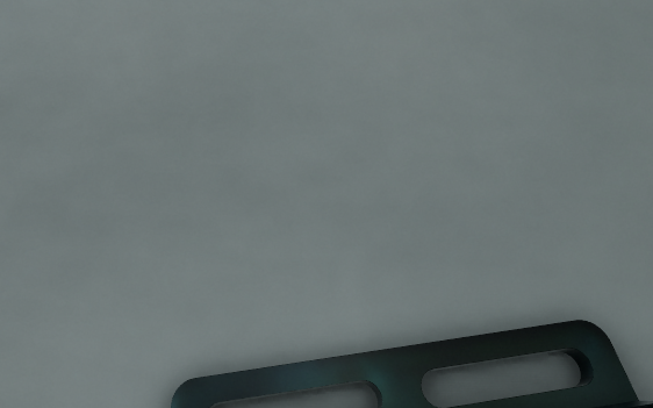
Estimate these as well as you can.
the point at (298, 364) distance to camera: 178 mm
the point at (165, 68) distance from viewpoint: 232 mm
the point at (373, 271) depth estimate: 204 mm
the point at (487, 85) camera range: 249 mm
camera depth of the point at (21, 294): 182 mm
